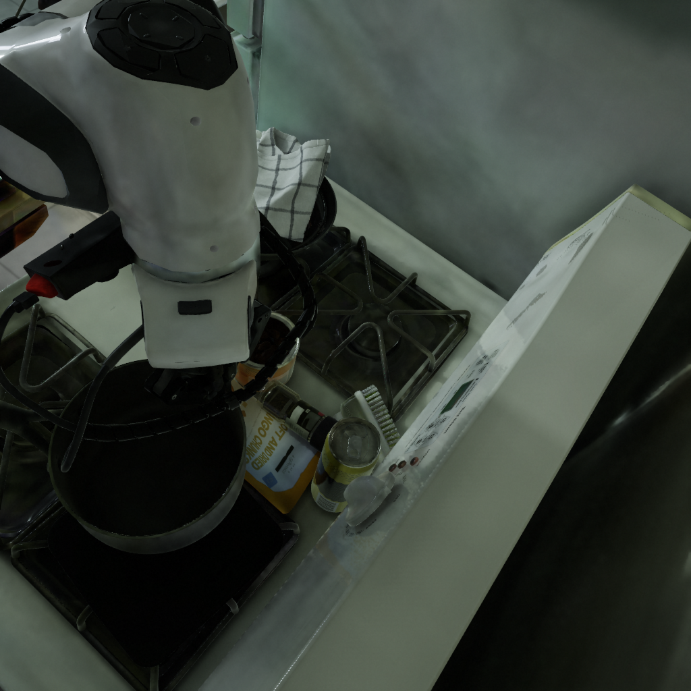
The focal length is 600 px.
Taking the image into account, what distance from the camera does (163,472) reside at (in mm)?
587

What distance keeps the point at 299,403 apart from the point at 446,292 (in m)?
0.320

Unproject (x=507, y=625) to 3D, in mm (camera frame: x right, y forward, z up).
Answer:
(218, 800, -375)

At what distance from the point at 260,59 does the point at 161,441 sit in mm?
652

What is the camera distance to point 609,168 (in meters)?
0.710

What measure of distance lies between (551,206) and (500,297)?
0.530 ft

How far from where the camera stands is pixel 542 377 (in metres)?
0.510

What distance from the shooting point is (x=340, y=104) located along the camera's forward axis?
2.959ft

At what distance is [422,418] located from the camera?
60.1cm

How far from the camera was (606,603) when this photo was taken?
57.7 cm

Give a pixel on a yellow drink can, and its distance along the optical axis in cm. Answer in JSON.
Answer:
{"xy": [361, 443], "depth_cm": 59.1}

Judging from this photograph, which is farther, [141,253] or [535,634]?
[535,634]

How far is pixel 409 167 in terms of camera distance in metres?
0.896

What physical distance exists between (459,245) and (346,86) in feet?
0.958

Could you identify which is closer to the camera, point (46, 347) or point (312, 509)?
point (312, 509)

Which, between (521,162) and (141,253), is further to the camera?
(521,162)

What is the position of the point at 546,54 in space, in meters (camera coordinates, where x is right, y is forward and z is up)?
(0.226, 0.672, 0.327)

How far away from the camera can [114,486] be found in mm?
574

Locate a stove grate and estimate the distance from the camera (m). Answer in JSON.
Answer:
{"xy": [434, 364], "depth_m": 0.802}
